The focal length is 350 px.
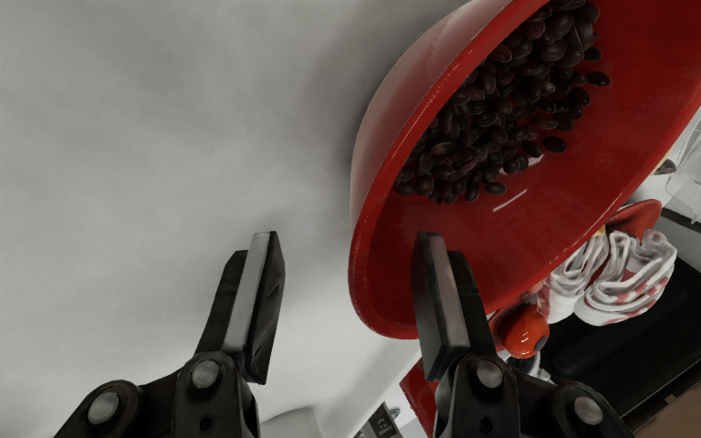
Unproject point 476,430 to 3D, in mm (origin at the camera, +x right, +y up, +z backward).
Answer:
(23, -39, -65)

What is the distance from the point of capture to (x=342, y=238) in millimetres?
183

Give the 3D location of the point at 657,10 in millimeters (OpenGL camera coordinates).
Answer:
(105, 71, -118)

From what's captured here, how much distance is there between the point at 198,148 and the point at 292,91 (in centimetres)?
3.7

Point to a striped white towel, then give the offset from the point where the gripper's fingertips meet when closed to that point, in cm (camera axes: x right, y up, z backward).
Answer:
[653,265], offset (28.2, -3.5, -20.8)

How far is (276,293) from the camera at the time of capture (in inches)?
3.82

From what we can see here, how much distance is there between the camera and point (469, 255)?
0.195m

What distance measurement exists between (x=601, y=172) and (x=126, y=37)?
0.204 meters

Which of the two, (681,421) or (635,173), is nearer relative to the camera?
(635,173)

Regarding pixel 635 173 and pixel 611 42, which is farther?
pixel 635 173

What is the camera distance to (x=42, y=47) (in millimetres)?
82

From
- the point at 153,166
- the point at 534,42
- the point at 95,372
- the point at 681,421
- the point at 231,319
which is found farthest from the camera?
the point at 681,421

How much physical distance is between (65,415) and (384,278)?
175 millimetres

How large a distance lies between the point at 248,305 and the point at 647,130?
183 mm

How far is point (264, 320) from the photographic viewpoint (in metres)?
0.087

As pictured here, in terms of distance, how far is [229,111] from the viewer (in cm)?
11.2

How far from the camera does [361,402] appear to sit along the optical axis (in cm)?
33.7

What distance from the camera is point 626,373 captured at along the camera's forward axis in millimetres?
786
